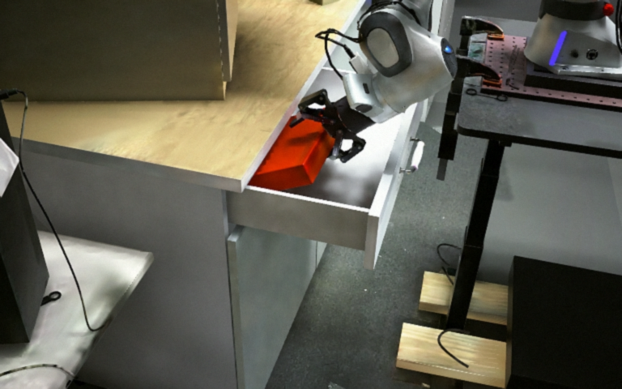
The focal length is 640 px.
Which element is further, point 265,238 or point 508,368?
point 508,368

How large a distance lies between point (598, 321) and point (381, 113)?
1.089 metres

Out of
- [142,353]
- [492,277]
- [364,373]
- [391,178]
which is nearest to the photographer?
[391,178]

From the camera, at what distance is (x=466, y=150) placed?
2851 millimetres

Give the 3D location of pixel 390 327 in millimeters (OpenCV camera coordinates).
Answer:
(251, 417, 2019)

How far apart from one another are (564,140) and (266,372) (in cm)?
94.4

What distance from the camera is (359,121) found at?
1196mm

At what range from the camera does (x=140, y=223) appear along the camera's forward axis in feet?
4.202

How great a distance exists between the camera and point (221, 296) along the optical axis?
1339mm

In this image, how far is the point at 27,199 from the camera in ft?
3.473

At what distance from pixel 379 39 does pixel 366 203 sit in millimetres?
354

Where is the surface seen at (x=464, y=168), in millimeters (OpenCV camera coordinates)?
(655, -112, 2738)

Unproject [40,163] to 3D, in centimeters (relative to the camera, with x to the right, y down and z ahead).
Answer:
(-53.4, -6.1, 126.4)

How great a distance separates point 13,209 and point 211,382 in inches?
28.46

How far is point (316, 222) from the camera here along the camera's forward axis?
119.3cm

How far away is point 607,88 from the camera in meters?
1.327

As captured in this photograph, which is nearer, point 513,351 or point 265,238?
point 265,238

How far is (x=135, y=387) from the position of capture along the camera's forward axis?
1.646 metres

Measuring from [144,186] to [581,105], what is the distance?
0.898 meters

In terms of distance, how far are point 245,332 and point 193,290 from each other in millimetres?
161

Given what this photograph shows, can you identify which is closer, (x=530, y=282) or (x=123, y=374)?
(x=123, y=374)

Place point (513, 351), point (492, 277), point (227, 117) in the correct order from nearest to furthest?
point (227, 117)
point (513, 351)
point (492, 277)

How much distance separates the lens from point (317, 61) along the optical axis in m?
1.510
